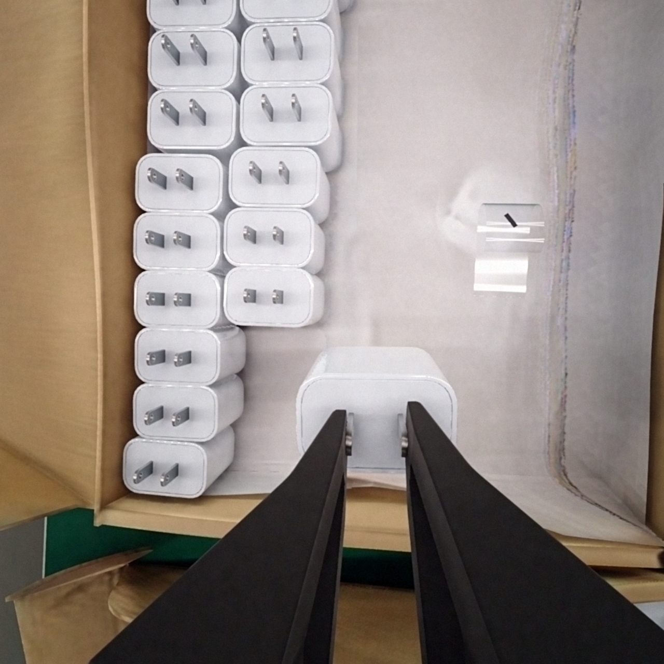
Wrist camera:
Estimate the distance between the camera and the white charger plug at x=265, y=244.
About 212 millimetres from the camera.
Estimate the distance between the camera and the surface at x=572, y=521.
About 206 millimetres from the camera.
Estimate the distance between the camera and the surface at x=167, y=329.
About 219 millimetres from the camera.
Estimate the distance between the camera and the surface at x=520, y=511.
About 65 millimetres from the camera.
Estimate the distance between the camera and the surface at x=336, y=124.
About 227 millimetres from the camera.
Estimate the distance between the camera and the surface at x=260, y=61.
About 208 millimetres from the camera.
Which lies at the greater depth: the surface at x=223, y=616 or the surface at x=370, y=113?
It's the surface at x=370, y=113.
